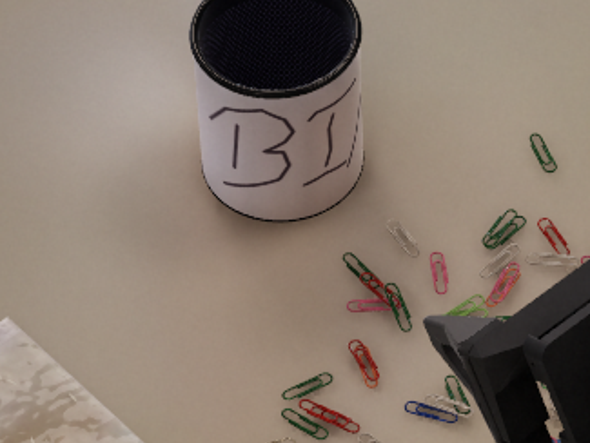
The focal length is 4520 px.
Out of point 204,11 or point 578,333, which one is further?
point 204,11

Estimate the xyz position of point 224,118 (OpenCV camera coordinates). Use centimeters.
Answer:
(-3.5, -5.1, 223.2)

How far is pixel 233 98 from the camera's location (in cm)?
221.5

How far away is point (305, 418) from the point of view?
219.7 cm

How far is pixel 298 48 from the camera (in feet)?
7.536

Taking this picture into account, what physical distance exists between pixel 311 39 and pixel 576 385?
599 millimetres

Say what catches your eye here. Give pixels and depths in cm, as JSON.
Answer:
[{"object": "white bin cup", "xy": [249, 53], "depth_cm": 229.7}]

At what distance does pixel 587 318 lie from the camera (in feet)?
5.615

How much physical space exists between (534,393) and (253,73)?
601mm

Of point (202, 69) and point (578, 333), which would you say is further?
point (202, 69)

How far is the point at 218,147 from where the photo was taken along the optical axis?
2255 millimetres

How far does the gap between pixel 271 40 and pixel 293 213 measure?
0.297 ft

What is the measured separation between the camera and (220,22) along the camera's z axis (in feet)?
7.433

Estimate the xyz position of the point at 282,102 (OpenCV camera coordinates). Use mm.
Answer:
(-6, -58, 2208)

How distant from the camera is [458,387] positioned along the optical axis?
2204mm

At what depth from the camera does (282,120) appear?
2.219 meters

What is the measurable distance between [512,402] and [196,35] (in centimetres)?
53.9

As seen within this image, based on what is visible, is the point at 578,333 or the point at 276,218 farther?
the point at 276,218
